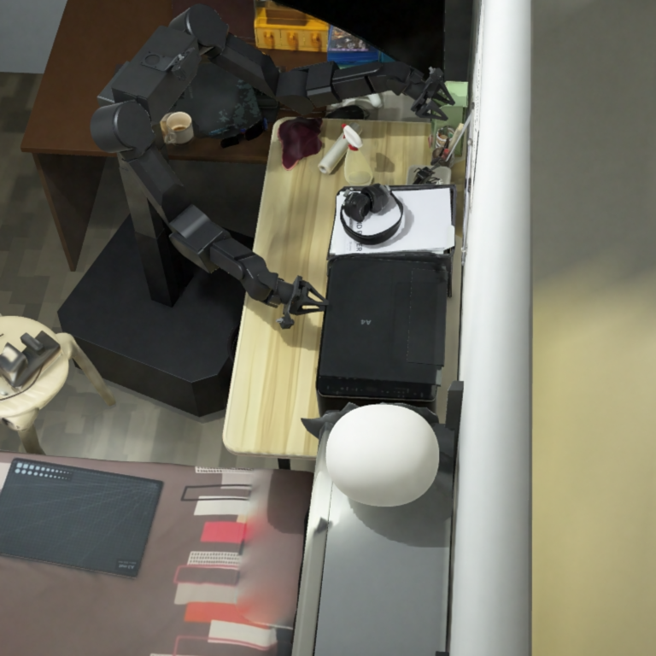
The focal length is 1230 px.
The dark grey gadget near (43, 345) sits 3.70 meters from the camera.
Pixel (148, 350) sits 3.96 meters from the camera.
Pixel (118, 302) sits 4.07 meters from the camera.
